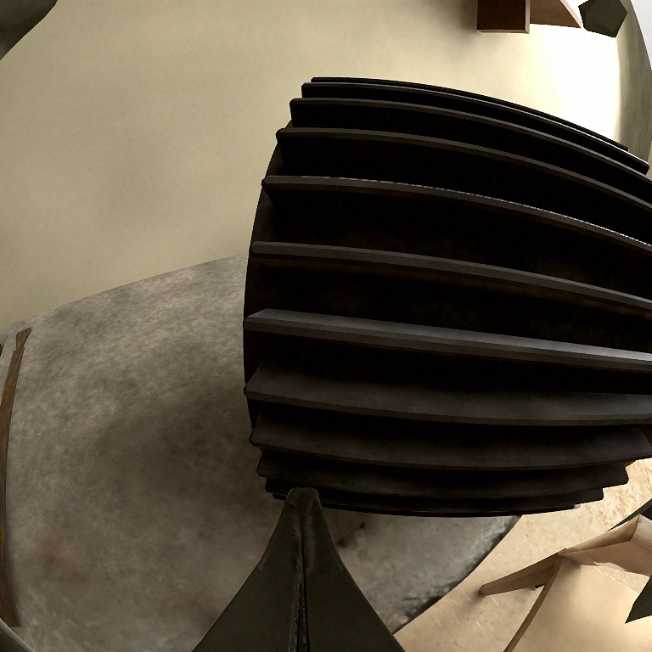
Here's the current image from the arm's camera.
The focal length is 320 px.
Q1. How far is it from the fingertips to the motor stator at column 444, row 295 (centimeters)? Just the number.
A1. 7.6

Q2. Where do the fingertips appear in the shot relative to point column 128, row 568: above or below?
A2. Above.

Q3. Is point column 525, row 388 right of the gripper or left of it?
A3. right

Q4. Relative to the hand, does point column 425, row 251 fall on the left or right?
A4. right

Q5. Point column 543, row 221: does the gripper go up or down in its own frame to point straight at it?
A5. up

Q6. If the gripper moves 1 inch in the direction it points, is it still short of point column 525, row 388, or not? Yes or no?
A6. No.

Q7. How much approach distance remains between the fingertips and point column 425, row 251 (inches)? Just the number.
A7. 1.2

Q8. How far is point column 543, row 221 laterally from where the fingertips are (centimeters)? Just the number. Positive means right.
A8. +6.9

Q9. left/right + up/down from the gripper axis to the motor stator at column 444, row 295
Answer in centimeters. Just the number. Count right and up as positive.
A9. [+4.3, +5.7]

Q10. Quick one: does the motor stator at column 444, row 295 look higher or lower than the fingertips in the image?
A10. Higher.

